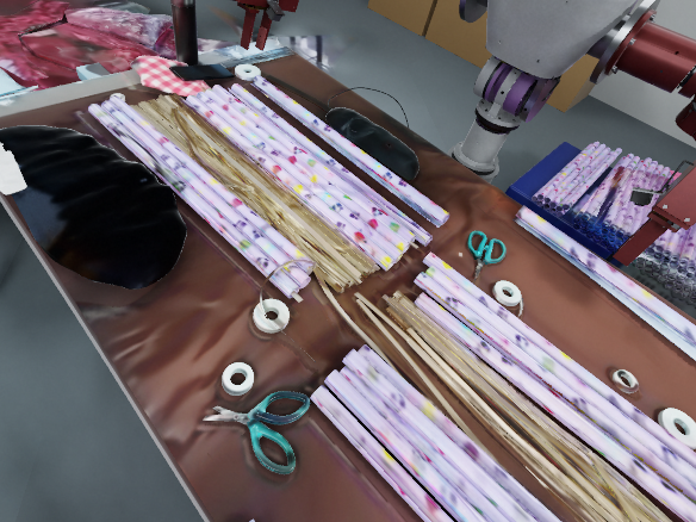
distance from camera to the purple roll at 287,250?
802 mm
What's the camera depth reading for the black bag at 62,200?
733 mm
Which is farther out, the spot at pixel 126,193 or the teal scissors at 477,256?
the teal scissors at 477,256
